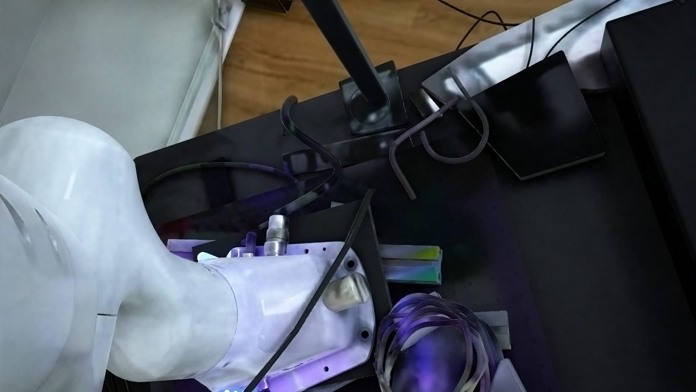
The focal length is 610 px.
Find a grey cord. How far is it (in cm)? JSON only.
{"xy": [485, 135], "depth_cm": 68.5}
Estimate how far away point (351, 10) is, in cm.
173.0
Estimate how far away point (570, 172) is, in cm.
70.8
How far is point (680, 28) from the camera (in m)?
0.62
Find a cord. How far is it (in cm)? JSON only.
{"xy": [294, 179], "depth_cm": 79.4}
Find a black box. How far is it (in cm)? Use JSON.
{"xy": [523, 122], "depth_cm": 69.9}
